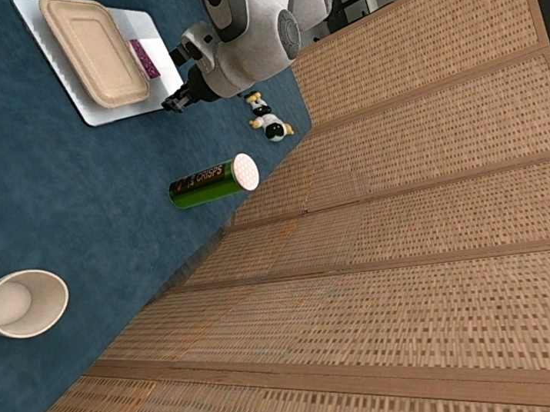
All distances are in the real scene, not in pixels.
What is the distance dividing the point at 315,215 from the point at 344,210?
6.37 inches

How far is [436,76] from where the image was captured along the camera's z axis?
138.1 cm

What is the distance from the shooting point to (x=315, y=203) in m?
1.56

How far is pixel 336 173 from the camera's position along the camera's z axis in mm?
1545

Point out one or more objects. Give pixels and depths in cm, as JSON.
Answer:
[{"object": "beige food box lid", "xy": [112, 70], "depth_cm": 62.2}, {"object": "white paper cup", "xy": [12, 305], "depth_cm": 45.8}, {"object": "green chips can", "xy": [208, 182], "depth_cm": 65.6}]

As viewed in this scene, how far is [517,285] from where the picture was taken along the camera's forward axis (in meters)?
0.58

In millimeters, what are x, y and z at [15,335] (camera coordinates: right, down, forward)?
(-300, 152, 391)

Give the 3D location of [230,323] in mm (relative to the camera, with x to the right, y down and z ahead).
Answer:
(-119, 331, 880)

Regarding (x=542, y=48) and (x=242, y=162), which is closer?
(x=242, y=162)

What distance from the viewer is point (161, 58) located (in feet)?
2.60

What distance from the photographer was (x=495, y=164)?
110.6 cm

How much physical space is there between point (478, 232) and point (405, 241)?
0.710 feet

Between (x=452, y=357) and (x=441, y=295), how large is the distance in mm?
216

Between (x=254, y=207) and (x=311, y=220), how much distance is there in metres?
0.46

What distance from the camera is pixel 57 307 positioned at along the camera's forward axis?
44.0cm

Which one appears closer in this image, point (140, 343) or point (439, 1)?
point (140, 343)

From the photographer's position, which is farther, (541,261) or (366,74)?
(366,74)

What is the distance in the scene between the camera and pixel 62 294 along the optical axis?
1.453 ft
